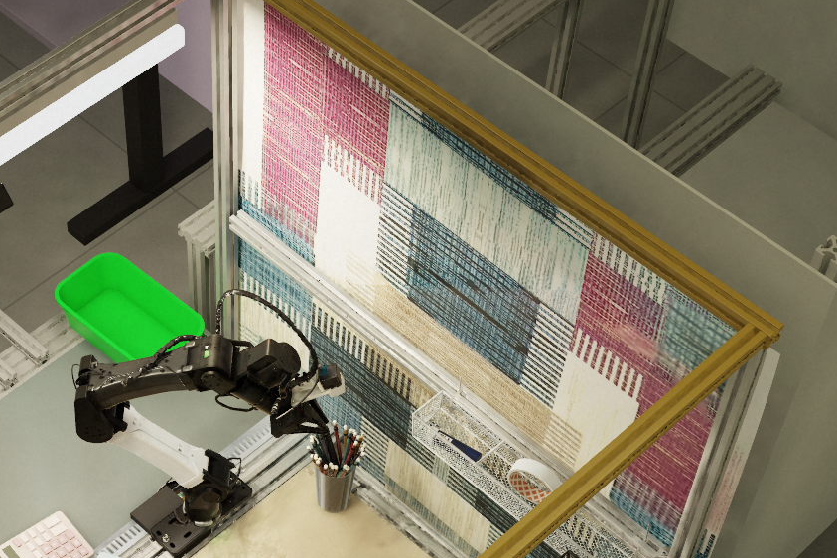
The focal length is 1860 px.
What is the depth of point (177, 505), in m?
3.417
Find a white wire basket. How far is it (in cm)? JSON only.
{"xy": [441, 437], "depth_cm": 303.7}
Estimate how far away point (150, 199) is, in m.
4.881
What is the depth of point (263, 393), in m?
3.058
